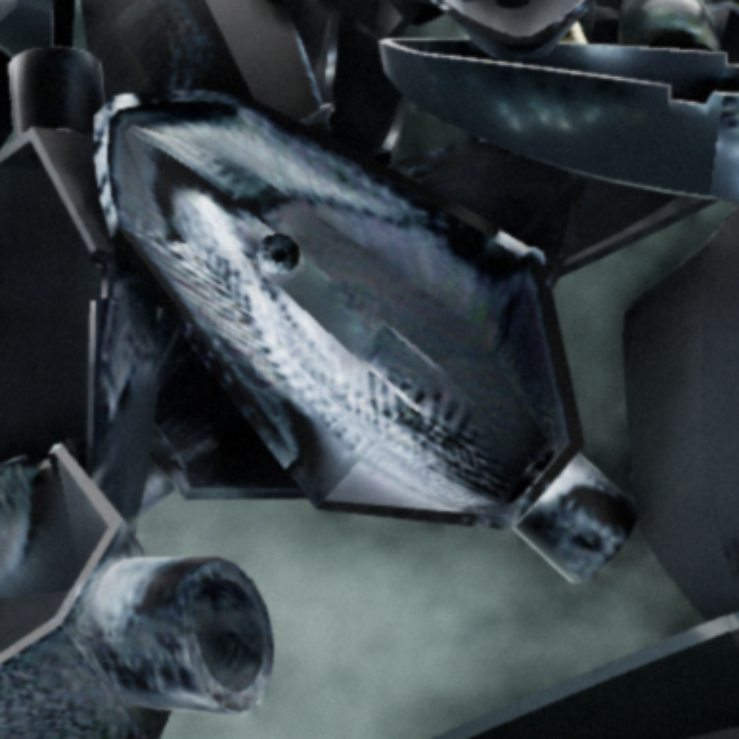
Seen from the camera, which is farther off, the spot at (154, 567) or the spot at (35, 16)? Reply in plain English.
That's the spot at (35, 16).

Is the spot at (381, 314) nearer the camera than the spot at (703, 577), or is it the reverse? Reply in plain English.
The spot at (703, 577) is closer.

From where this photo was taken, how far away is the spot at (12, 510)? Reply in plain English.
145 mm from the camera.

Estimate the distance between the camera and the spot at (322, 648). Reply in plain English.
Somewhere near 156 mm.

